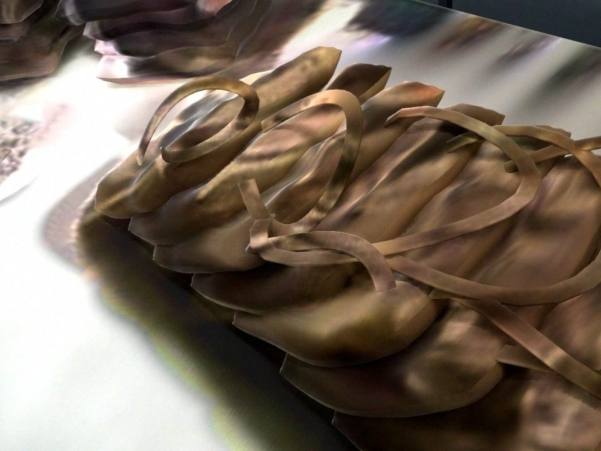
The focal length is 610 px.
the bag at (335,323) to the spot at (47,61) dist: 85 centimeters.
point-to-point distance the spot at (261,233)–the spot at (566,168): 29 centimeters.
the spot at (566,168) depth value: 55 centimeters.
